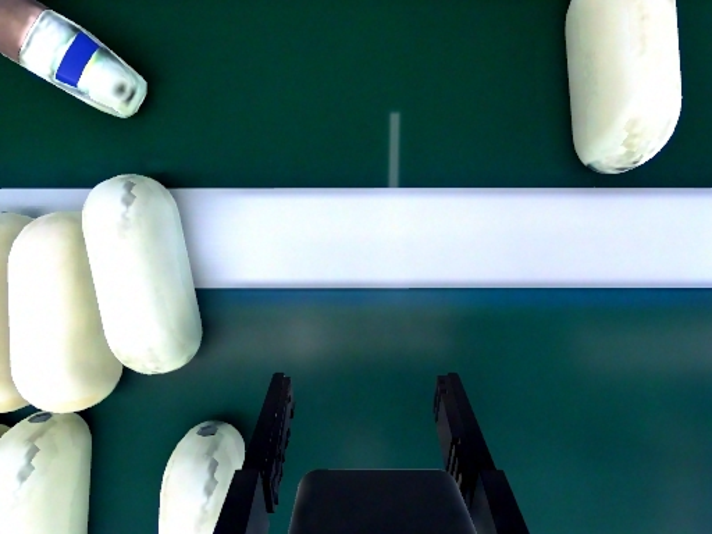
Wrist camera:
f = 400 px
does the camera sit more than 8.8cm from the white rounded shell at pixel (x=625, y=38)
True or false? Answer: True
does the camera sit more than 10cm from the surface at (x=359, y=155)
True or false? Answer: True
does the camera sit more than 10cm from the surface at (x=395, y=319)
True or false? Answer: True
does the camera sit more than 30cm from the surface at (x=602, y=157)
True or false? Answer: False
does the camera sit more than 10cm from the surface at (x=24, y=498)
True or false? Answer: True
